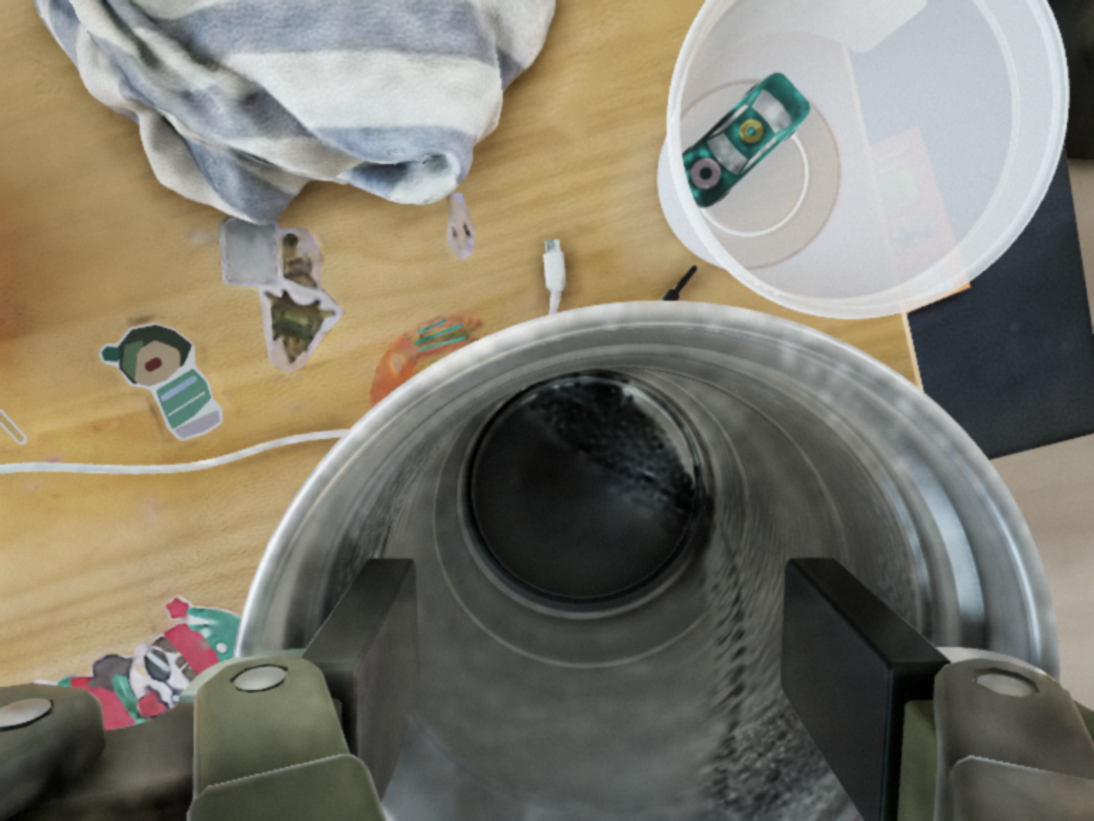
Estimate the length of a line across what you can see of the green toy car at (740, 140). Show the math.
Real size ~ 2.6 cm
Endpoints: (720, 119), (760, 161)
Apparent size = sqrt((760 - 720)**2 + (161 - 119)**2) = 58 px
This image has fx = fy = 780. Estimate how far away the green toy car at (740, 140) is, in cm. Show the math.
Depth = focal length * real size / apparent size = 780 * 2.6 / 58 = 35.0 cm
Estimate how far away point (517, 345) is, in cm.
8.6
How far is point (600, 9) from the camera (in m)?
0.352
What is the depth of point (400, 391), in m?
0.087
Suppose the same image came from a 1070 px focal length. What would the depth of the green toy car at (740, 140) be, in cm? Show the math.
Depth = focal length * real size / apparent size = 1070 * 2.6 / 58 = 48.0 cm
